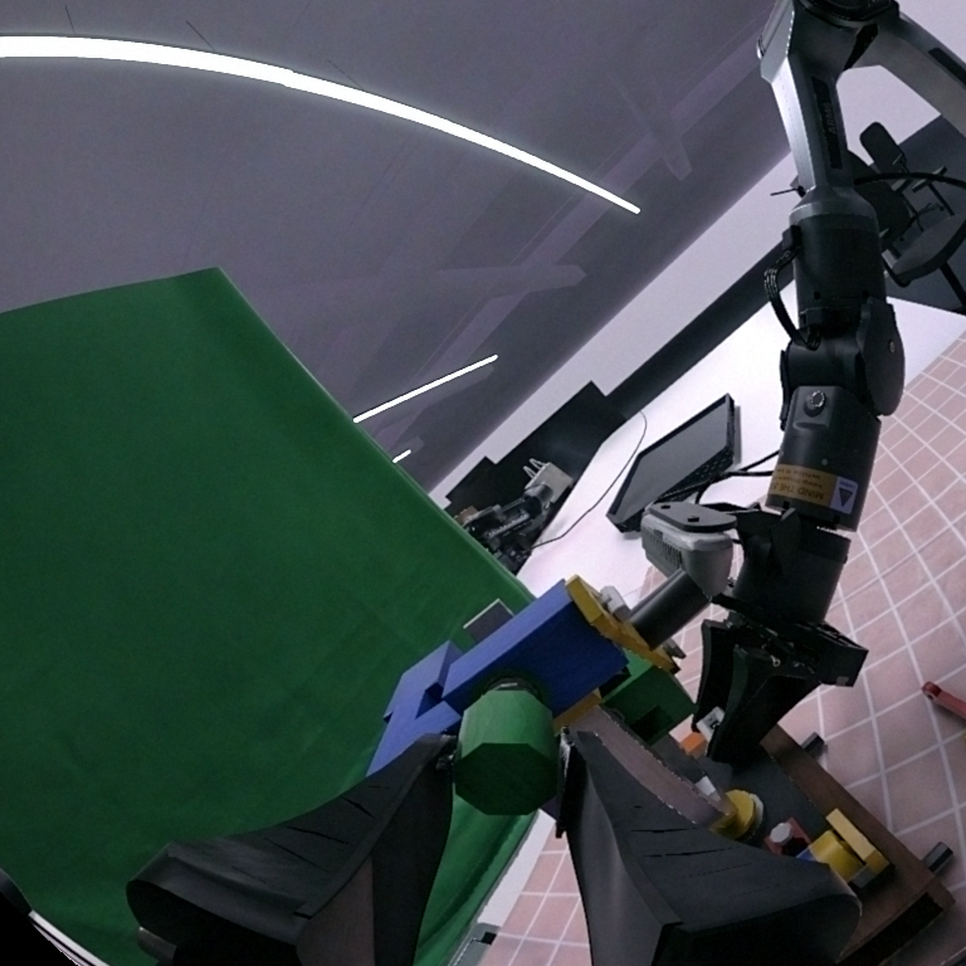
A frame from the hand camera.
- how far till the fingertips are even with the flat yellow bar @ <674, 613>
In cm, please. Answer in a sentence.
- For the fingertips to be even with the flat yellow bar @ <674, 613>, the arm must advance 5.1 cm.
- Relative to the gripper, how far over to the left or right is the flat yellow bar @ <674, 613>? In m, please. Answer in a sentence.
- Seen from the wrist camera, the flat yellow bar @ <674, 613> is offset from the fingertips by 0.050 m right.
